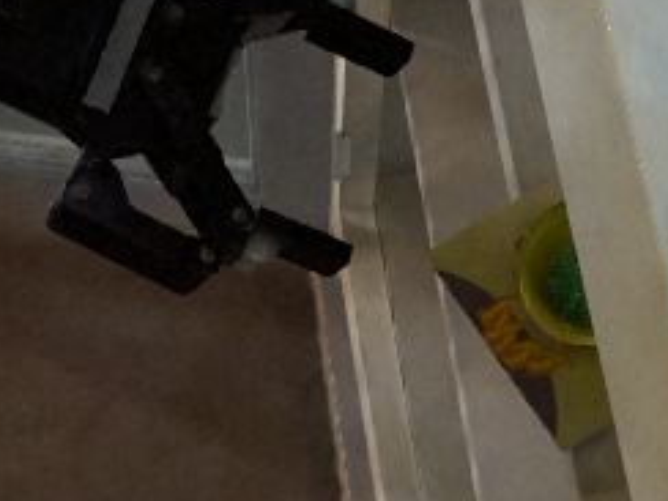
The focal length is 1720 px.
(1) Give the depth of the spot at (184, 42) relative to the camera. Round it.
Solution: about 0.6 m
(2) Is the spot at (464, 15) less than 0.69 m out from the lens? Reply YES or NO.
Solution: NO
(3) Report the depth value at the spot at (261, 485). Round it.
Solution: about 1.4 m
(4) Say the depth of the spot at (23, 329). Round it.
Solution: about 1.4 m
